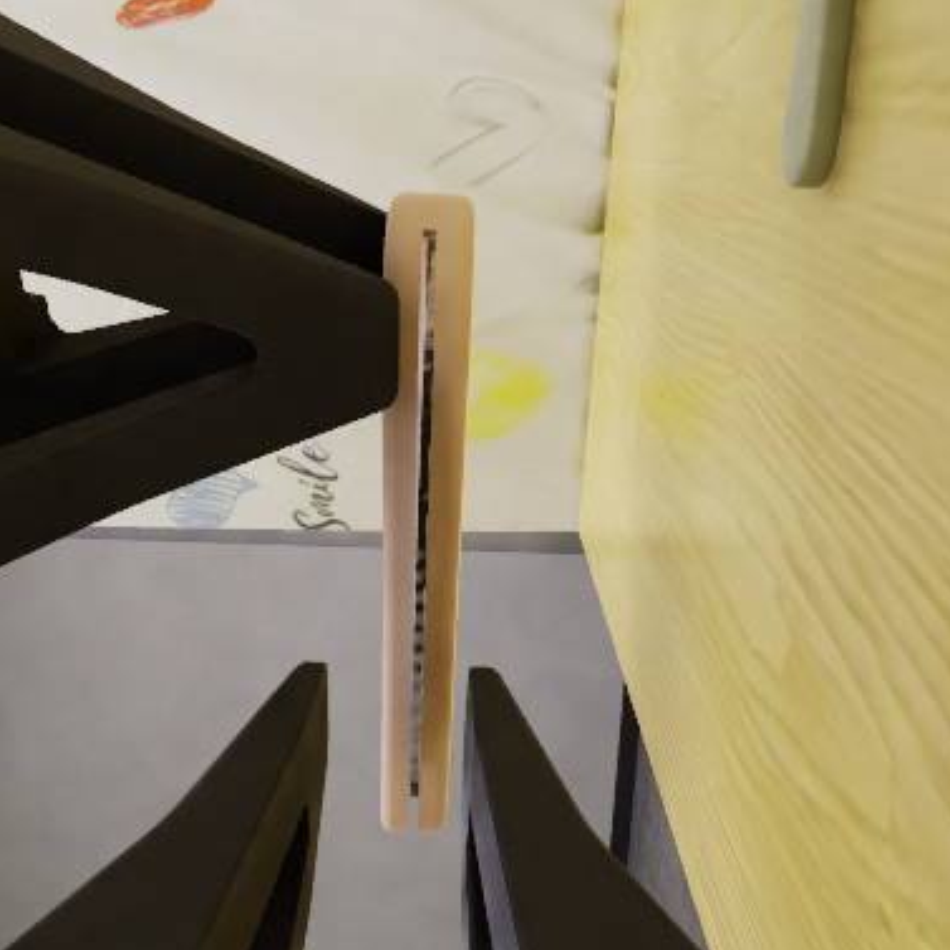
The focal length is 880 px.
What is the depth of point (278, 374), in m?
0.096
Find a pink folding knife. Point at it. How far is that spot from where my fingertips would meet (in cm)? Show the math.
Where the fingertips would meet: pixel (397, 705), depth ~ 10.4 cm
Pink folding knife: pixel (439, 343), depth ~ 10.0 cm
Forward = object depth - fingertip depth = 10.0 - 10.4 = -0.4 cm
Right of the fingertips ~ 0.5 cm
Down from the fingertips ~ -4.2 cm
Distance = sqrt(forward**2 + right**2 + down**2) = sqrt((-0.4)**2 + 0.5**2 + (-4.2)**2) = 4.2 cm
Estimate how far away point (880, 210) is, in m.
0.238
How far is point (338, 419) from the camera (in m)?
0.100
